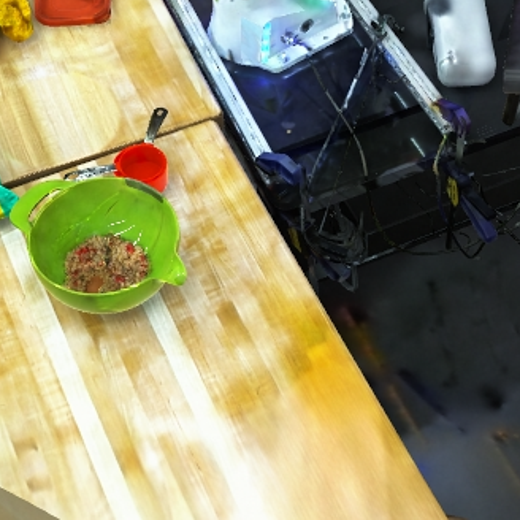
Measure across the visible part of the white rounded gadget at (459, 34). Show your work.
True size ~ 9.6 cm
Endpoints: (426, 40), (489, 29)
Size in pixels = sqrt((489 - 426)**2 + (40 - 29)**2) = 64 px
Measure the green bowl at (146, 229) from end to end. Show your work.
True size ~ 19.3 cm
Endpoints: (33, 270), (170, 205)
Size in pixels = sqrt((170 - 33)**2 + (270 - 205)**2) = 152 px
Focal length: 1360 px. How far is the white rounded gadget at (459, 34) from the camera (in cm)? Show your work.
Depth = focal length * true size / size in pixels = 1360 * 9.6 / 64 = 204.0 cm
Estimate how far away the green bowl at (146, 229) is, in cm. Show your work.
Depth = focal length * true size / size in pixels = 1360 * 19.3 / 152 = 172.7 cm
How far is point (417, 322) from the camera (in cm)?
282.1
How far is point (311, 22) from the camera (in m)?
2.041
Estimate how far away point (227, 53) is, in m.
2.051
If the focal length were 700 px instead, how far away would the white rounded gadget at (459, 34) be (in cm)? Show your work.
Depth = focal length * true size / size in pixels = 700 * 9.6 / 64 = 105.0 cm
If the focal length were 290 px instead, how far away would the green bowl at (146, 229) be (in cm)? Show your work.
Depth = focal length * true size / size in pixels = 290 * 19.3 / 152 = 36.8 cm
